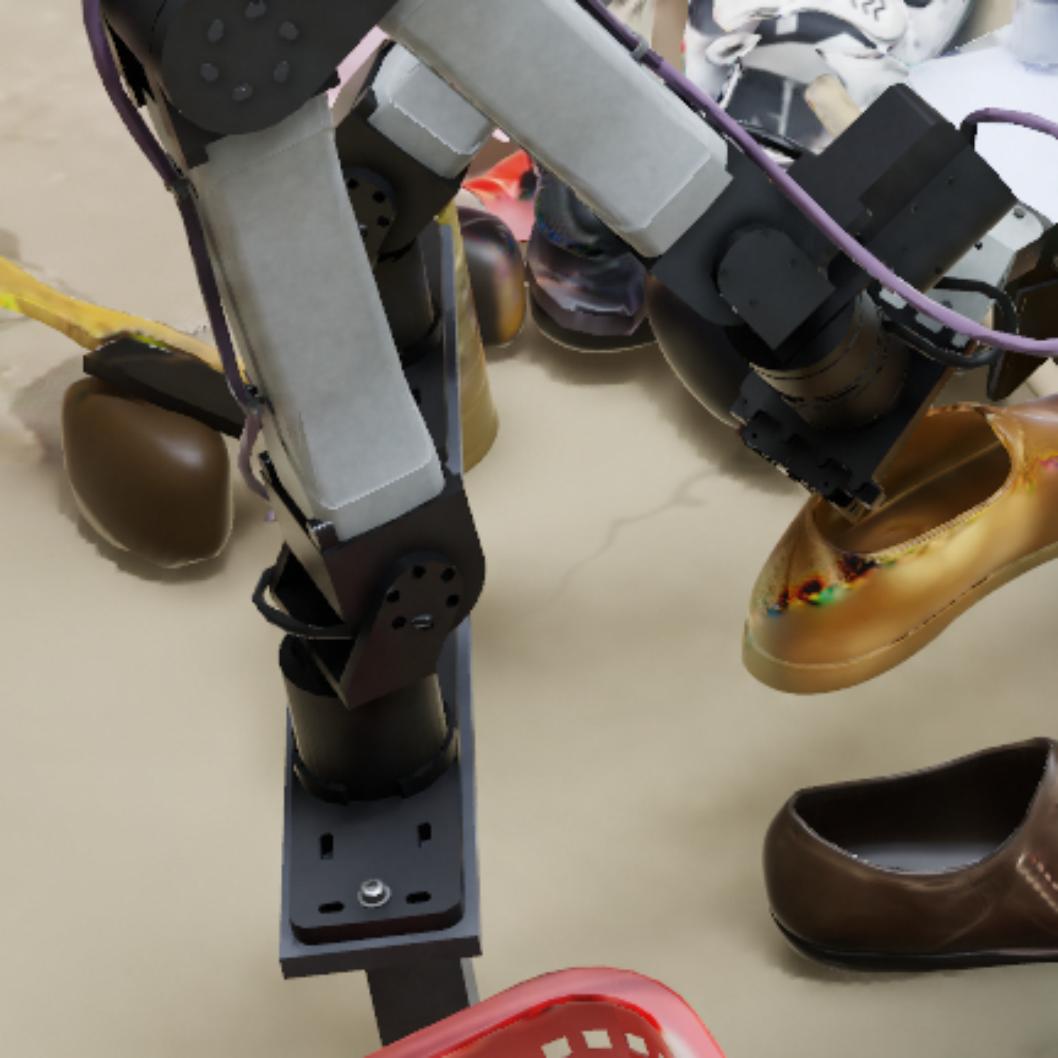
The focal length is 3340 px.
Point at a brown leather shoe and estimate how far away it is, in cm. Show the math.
Location: (1051, 895)
Opposite edges: (1046, 737), (1056, 962)
Span in pixels = sqrt((1056 - 1046)^2 + (962 - 737)^2) = 225 px
True span: about 10.6 cm
Depth = focal length * true span / span in pixels = 3340 * 10.6 / 225 = 157.4 cm
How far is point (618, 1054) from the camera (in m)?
1.29
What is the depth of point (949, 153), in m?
1.35
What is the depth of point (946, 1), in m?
1.90
